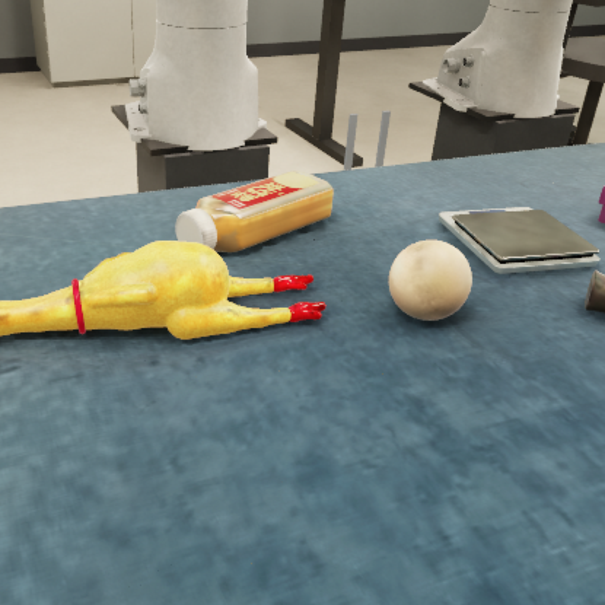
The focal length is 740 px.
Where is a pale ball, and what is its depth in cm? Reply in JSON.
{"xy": [423, 270], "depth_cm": 55.6}
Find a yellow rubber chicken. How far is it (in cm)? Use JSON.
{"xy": [172, 289], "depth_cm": 53.5}
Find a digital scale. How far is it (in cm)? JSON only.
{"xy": [512, 245], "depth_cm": 67.1}
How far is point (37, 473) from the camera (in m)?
0.431
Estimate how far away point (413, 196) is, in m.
0.813
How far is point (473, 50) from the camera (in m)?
1.097
